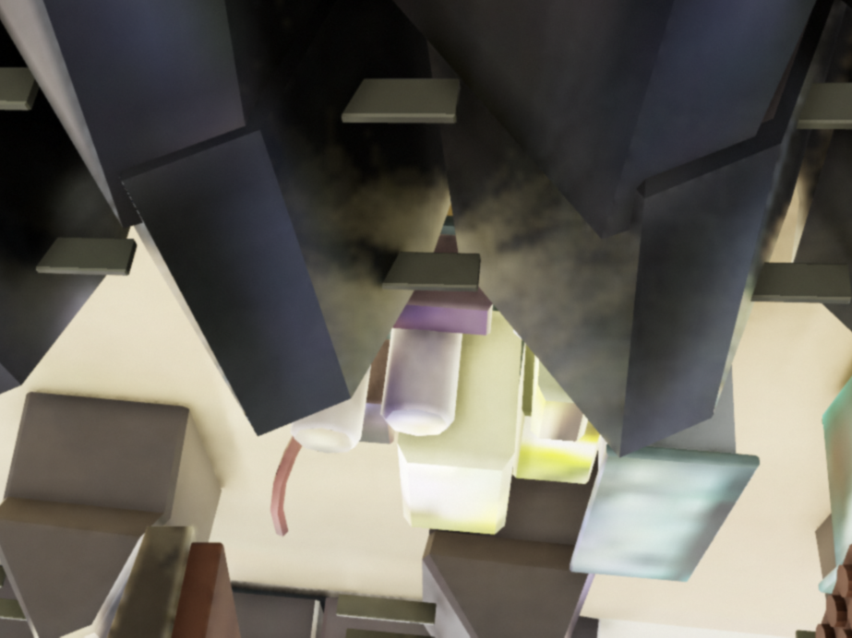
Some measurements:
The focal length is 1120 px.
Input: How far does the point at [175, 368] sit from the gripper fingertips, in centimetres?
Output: roughly 9 centimetres
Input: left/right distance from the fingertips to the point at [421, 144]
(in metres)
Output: 0.01 metres to the left to line up with the point at [421, 144].
